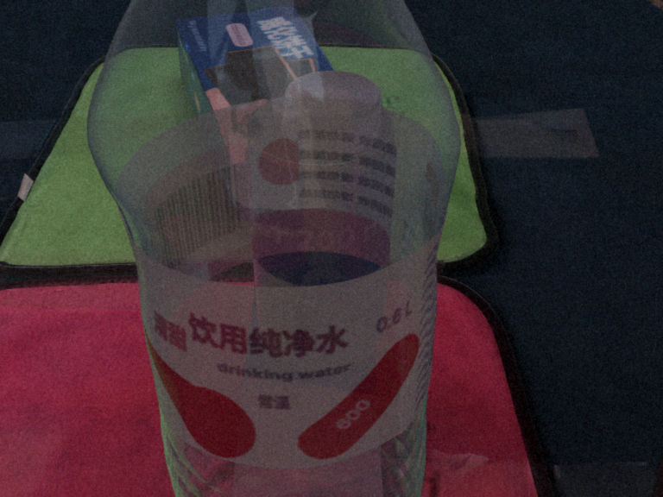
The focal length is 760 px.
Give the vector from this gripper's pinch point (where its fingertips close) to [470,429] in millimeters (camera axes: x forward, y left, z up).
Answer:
(262, -72, -58)

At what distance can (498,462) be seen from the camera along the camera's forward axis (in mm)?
336

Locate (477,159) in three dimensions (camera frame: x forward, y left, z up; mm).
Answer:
(527, -101, 62)

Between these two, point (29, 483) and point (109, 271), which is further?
point (109, 271)

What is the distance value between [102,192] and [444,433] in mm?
275

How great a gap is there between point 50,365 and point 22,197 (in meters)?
0.151

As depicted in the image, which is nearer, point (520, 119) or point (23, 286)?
point (23, 286)

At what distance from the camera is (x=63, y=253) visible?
44.7 centimetres

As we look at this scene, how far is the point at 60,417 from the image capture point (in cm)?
35.5

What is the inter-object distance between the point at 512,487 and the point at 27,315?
261 mm

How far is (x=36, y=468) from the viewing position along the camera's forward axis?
13.11 inches

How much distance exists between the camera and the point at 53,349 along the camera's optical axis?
38.8cm

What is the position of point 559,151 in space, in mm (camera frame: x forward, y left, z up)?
(539, -161, 69)

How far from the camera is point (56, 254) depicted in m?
0.447

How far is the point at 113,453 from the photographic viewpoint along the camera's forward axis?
0.338 metres

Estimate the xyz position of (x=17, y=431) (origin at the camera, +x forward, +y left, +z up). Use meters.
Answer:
(0.349, 0.143, -0.084)

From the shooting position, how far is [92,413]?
356mm

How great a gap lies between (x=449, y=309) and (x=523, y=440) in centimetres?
8.9

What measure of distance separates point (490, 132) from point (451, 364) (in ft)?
0.771

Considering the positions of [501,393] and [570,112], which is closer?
[501,393]

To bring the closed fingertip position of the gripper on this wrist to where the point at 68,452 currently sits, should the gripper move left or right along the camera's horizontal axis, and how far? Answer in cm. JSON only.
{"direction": "left", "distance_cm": 10.8}

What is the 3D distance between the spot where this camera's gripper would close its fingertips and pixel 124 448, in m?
0.273

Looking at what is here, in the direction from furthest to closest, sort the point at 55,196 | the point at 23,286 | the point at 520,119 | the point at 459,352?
the point at 520,119 > the point at 55,196 > the point at 23,286 > the point at 459,352

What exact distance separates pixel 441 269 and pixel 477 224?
0.164 ft

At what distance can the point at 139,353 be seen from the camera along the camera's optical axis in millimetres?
386

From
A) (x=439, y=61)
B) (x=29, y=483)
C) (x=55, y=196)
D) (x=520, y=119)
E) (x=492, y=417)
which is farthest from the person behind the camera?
(x=439, y=61)

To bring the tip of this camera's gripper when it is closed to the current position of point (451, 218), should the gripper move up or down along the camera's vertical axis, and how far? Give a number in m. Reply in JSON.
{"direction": "up", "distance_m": 0.044}
